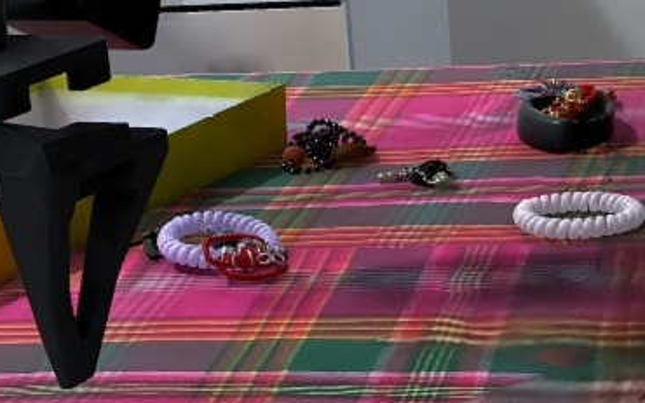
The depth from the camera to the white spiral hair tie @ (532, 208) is one hundred twenty-one centimetres.
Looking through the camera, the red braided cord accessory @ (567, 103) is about one hundred thirty-five centimetres away.
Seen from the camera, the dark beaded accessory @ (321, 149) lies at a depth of one hundred thirty-four centimetres.
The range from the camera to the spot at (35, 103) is one hundred forty-five centimetres.
